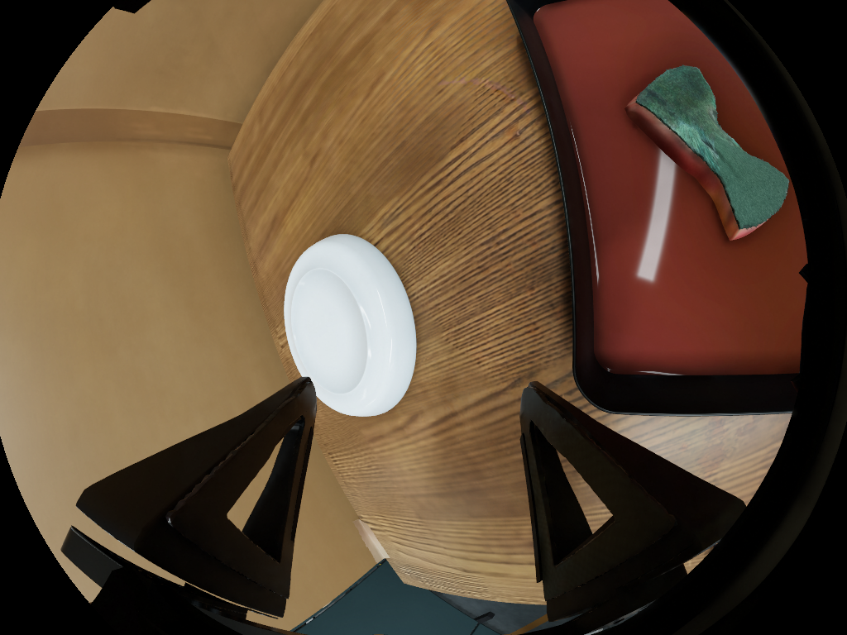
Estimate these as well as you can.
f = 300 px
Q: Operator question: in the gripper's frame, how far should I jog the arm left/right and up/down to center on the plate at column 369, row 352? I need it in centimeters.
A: 4.2 centimetres to the left; 7.3 centimetres down
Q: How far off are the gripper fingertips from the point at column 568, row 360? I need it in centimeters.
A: 11.9 centimetres
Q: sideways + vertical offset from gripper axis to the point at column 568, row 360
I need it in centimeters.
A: 9.3 centimetres to the right; 3.7 centimetres down
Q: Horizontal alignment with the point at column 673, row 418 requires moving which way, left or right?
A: right
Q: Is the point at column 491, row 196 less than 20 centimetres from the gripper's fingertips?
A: yep
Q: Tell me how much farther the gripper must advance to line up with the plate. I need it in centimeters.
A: 12.3 centimetres
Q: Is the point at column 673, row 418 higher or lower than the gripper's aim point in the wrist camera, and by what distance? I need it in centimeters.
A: 4.9 centimetres down
